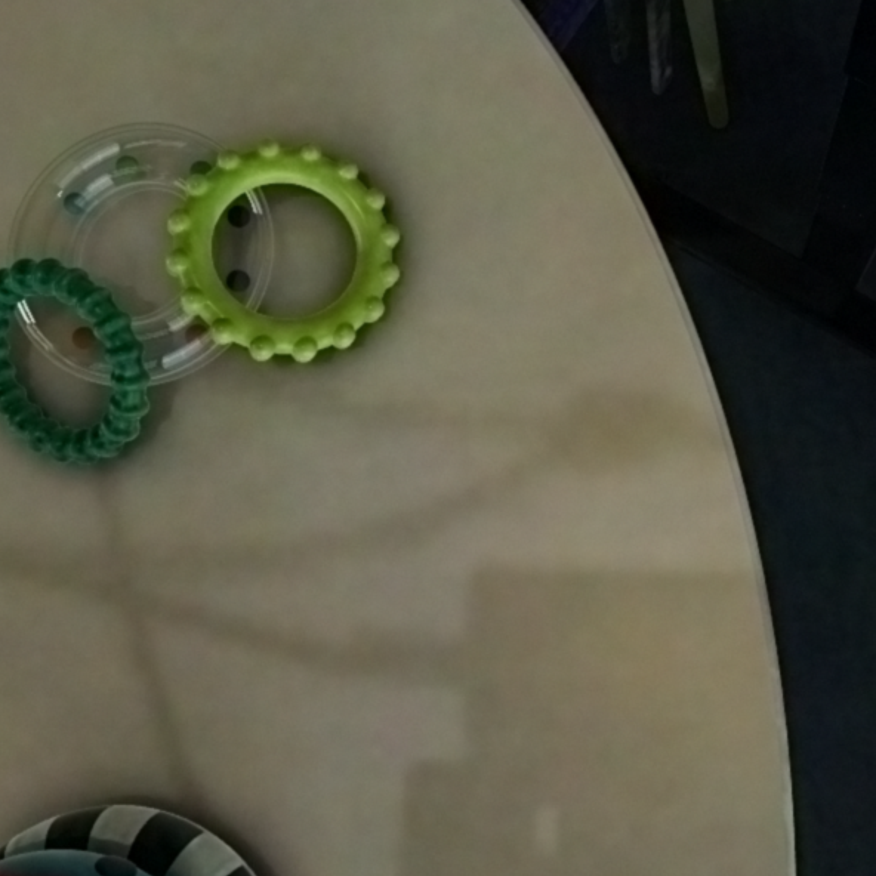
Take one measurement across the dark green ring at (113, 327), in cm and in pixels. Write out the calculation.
True span ≈ 6.1 cm
Edge pixels: (14, 263), (104, 456)
Apparent span = √((104 − 14)² + (456 − 263)²) = 213 px
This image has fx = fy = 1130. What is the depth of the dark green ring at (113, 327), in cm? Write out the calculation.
Depth = focal length × true span / apparent span = 1130 × 6.1 / 213 = 32.4 cm
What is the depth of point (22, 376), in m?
0.356
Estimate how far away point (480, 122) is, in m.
0.355
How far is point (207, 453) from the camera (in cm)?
34.3
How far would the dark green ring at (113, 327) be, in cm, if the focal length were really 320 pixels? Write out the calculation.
Depth = focal length × true span / apparent span = 320 × 6.1 / 213 = 9.2 cm
